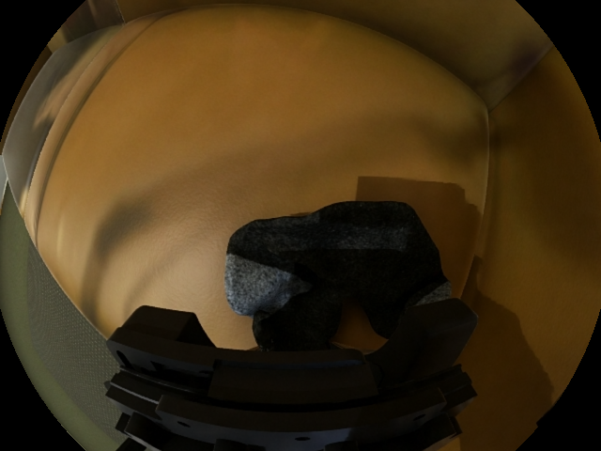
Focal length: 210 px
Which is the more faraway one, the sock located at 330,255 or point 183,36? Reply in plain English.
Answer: It would be point 183,36.
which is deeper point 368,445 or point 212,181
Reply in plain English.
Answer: It would be point 212,181.
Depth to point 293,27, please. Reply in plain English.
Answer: About 0.171 m from the camera.
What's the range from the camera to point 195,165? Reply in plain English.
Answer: That's 0.153 m.
